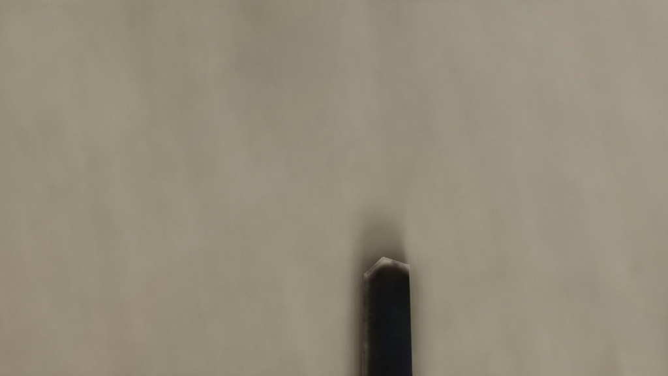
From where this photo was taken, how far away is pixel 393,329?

~124 millimetres.

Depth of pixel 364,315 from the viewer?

~125 millimetres.

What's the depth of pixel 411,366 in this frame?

~124 millimetres.

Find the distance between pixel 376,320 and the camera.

~125 millimetres.

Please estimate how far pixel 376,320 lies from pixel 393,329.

~4 millimetres.

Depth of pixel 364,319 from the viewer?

~125 millimetres.

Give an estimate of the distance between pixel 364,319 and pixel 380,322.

~3 millimetres.

